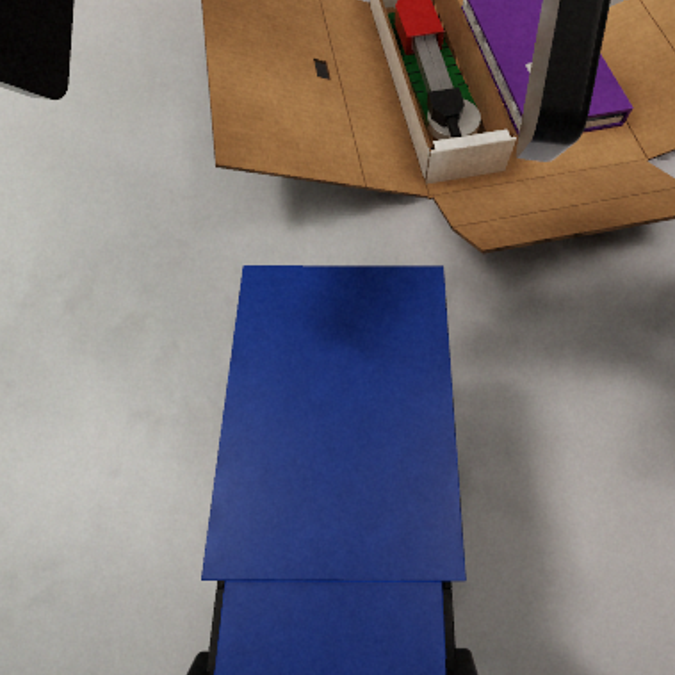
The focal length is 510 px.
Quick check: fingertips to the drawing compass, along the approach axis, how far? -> About 20.6 centimetres
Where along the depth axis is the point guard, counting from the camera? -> About 38.4 centimetres
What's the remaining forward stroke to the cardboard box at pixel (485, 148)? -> About 16.8 centimetres
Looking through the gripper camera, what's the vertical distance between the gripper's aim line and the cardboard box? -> Up 20.6 centimetres
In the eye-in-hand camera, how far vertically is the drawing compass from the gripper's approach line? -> Up 27.2 centimetres
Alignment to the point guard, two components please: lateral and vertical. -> Right 3.8 centimetres, up 32.5 centimetres
